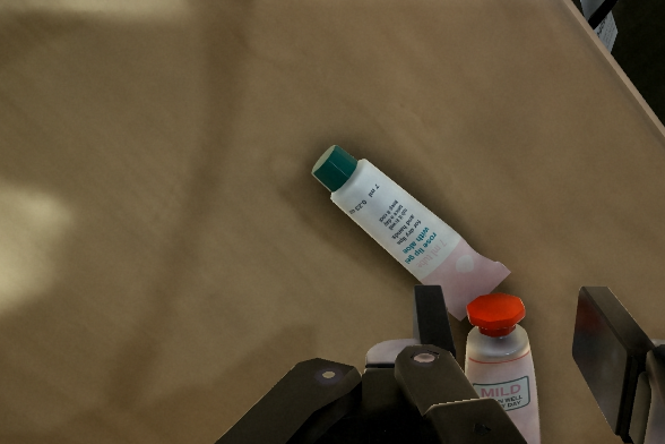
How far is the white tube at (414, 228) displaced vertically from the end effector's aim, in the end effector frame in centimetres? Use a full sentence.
To line the gripper up with the white tube at (414, 228) in its own frame, it must move 1.8 cm up.
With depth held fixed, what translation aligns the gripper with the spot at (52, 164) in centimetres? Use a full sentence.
Pointing the fingers straight at the spot at (52, 164) calls for a shift of 13.0 cm left and 3.5 cm up.
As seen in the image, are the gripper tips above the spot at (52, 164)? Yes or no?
No.
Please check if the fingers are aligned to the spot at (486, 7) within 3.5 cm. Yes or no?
no
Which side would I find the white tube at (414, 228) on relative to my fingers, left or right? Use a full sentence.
To bring the tool in line with the white tube at (414, 228), nudge it left.
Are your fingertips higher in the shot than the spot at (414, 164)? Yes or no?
No.
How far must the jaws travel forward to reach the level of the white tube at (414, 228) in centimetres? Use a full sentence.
The remaining forward travel before the fingers are even with the white tube at (414, 228) is 2.4 cm.
